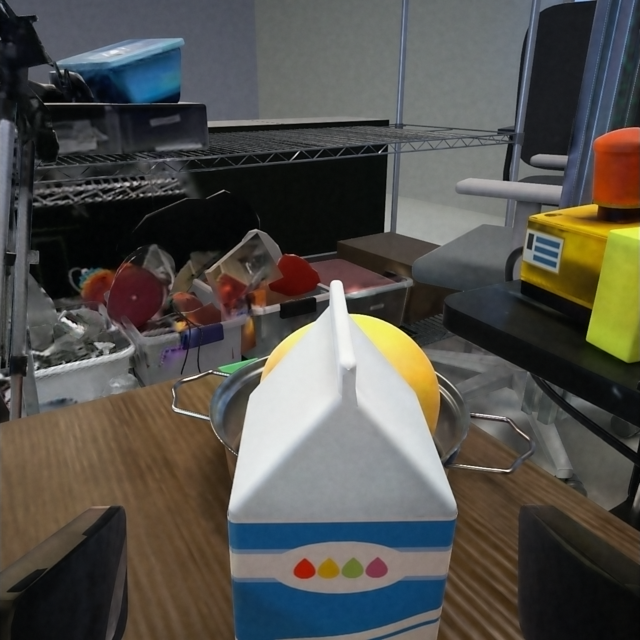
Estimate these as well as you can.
How far is the blue white milk carton @ 318,494 from where the picture was taken?
a. 6 in
b. 4 in
b
Pixel 254,470 or pixel 579,630: which one is farther away from the camera?
a. pixel 579,630
b. pixel 254,470
b
quick check: pixel 621,566 or pixel 604,308 closer to cam?
a. pixel 604,308
b. pixel 621,566
b
What's the additional depth of pixel 210,442 compared with pixel 263,519?
a. 3 in
b. 6 in
b
